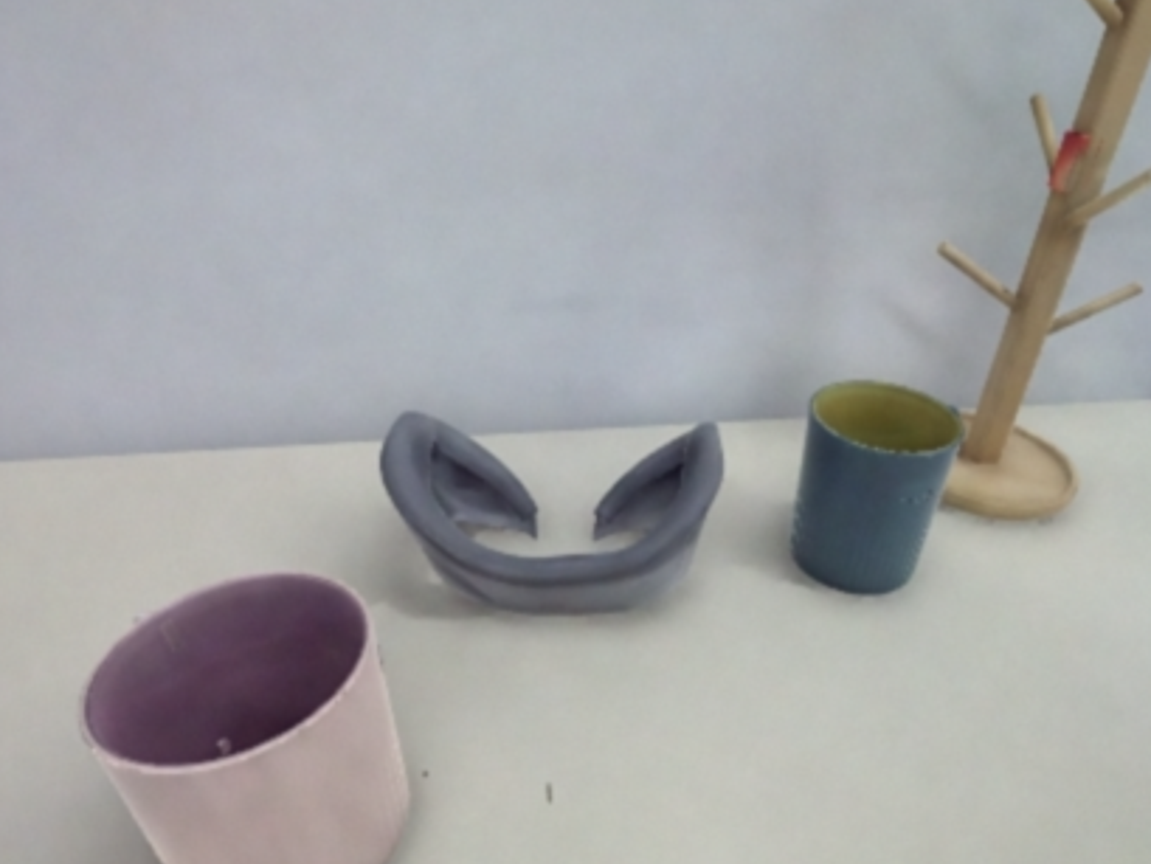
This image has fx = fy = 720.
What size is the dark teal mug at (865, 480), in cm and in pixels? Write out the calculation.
True span ≈ 12.2 cm
Edge pixels: (830, 588), (898, 385)
Span in pixels = √((898 − 830)² + (588 − 385)²) = 214 px
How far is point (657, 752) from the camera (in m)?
0.309
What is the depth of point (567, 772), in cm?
29.9
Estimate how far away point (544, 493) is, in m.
0.463
